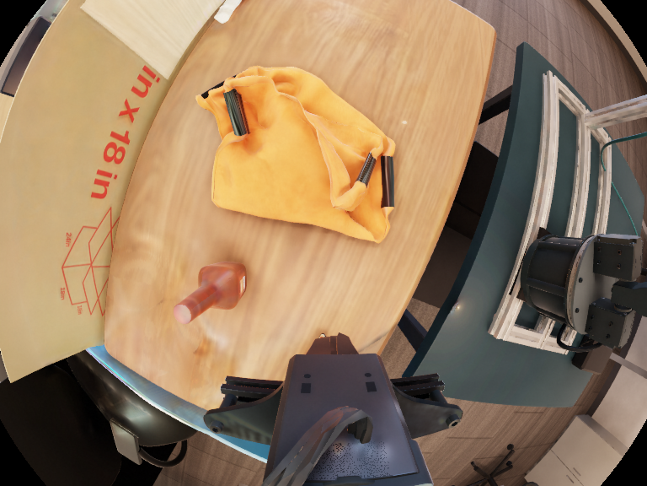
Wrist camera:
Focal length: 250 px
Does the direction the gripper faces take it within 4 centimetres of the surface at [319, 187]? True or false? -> False
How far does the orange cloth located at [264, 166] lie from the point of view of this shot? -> 21.3 centimetres.
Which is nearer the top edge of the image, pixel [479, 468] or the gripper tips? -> The gripper tips are closer to the top edge than pixel [479, 468].
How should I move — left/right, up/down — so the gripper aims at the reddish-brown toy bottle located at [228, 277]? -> 8.0 centimetres left and 2.8 centimetres up, then it's aligned.
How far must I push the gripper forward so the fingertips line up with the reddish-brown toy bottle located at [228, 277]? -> 5.7 centimetres ahead.
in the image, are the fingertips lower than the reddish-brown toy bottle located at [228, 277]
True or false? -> True.
